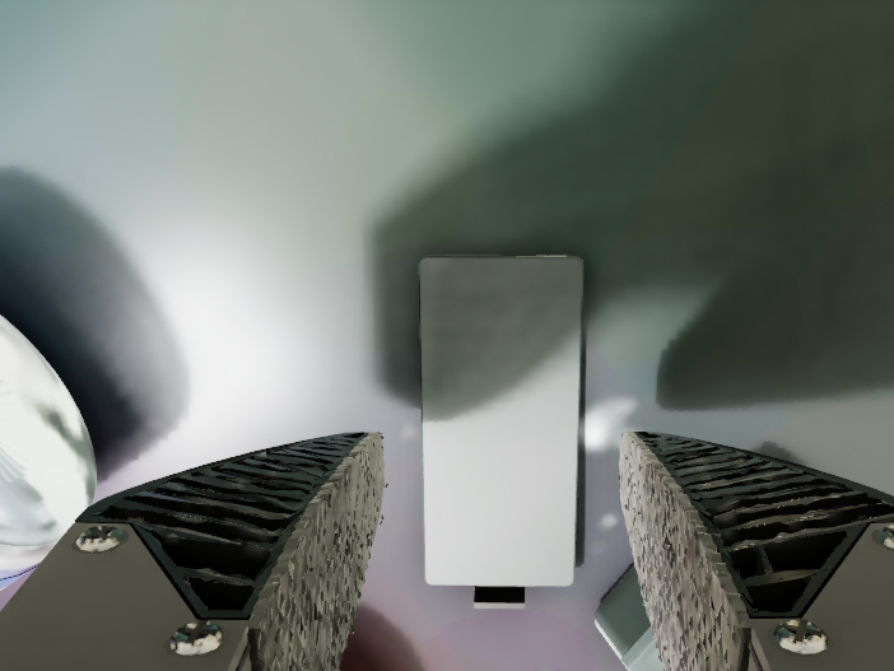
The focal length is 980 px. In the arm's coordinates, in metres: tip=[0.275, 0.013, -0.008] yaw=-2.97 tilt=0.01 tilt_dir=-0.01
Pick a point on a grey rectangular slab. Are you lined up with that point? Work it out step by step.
Grey rectangular slab: pixel (490, 536)
Spot straight below the gripper: (502, 422)
Gap right in the picture ~ -0.003 m
Gap up in the picture ~ -0.022 m
Picture right, in the arm's axes = (cos(yaw), sin(yaw)) = (cos(-2.97), sin(-2.97)) = (-0.985, -0.171)
Picture up, in the arm's axes = (-sin(yaw), cos(yaw)) = (0.171, -0.985)
Move = gap right * picture right + gap up * picture up = -0.003 * (-0.985, -0.171) + (-0.022) * (0.171, -0.985) = (-0.001, 0.022) m
Target = tip + move = (0.275, 0.013) + (-0.001, 0.022) = (0.274, 0.035) m
Length of the move = sqrt((-0.001)**2 + 0.022**2) = 0.022 m
Lined up (within 0.02 m)? 0.022 >= 0.02, so no
